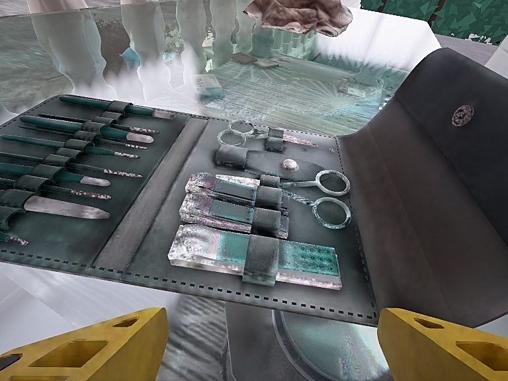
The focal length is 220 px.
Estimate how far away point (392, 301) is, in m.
0.091
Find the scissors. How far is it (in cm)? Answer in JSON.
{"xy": [298, 184], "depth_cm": 13.1}
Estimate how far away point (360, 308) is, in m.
0.089
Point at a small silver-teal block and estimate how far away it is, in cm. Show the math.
Location: (208, 209)
Opposite edges: (213, 226), (218, 200)
Size in the image = sqrt((218 - 213)^2 + (226 - 200)^2) = 26 px
Actual size: about 1.3 cm
Distance from the camera = focal length * actual size / size in the image = 220 * 1.3 / 26 = 11.0 cm
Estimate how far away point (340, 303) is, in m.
0.089
